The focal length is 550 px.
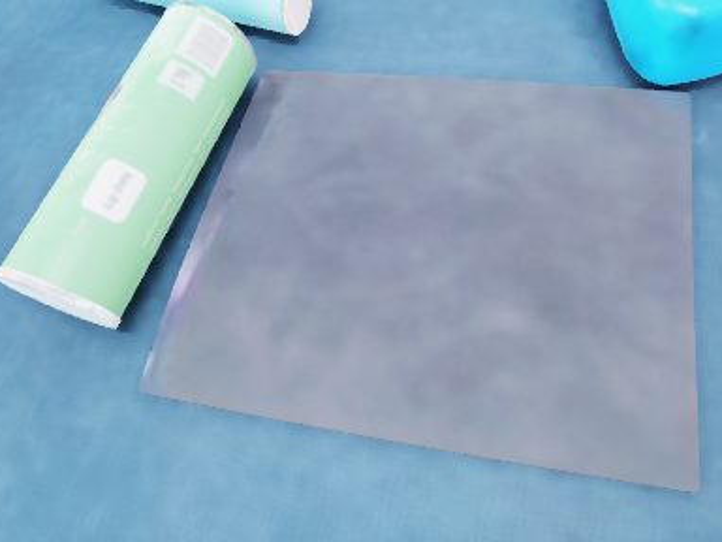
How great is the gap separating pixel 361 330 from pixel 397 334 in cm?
2.1

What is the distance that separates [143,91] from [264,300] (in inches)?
5.52

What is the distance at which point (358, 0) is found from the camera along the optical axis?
423 mm

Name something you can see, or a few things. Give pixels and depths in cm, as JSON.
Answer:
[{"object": "green chips can", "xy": [143, 115], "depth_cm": 31.9}, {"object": "dark grey sheet", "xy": [373, 266], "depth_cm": 32.9}]

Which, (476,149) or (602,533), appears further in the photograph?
(476,149)

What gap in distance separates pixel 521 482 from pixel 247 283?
0.19 metres

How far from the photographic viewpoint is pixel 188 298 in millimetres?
338

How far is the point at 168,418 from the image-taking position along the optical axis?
1.023ft

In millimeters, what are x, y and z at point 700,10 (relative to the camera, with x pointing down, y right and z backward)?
(-146, 191, -302)

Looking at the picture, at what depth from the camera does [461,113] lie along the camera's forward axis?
14.35 inches

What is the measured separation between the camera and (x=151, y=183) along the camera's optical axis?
316mm

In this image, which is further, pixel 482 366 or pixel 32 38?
pixel 32 38

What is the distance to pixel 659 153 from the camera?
1.091 ft

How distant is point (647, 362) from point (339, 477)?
0.17m

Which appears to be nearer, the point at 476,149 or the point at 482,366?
the point at 482,366

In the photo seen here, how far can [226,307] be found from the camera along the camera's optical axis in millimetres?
332

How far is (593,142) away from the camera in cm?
34.2

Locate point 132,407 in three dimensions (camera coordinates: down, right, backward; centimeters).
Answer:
(7.8, -13.0, -31.7)
